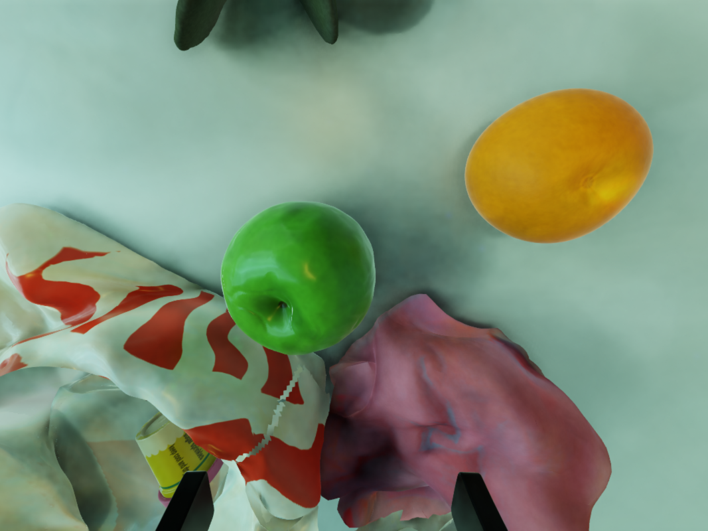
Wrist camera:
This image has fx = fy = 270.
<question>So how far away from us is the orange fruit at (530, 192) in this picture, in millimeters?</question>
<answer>That's 125 mm.</answer>
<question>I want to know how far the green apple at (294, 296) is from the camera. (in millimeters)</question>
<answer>That's 108 mm.</answer>
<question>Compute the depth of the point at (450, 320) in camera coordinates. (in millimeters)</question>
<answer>Close to 202 mm.</answer>
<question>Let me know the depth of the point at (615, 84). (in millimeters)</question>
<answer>It's about 167 mm away.</answer>
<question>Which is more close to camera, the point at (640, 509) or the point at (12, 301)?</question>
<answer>Closer: the point at (12, 301)</answer>
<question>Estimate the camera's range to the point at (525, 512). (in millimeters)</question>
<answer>Roughly 157 mm from the viewpoint.</answer>
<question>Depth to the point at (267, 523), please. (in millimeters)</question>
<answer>Maybe 143 mm.</answer>
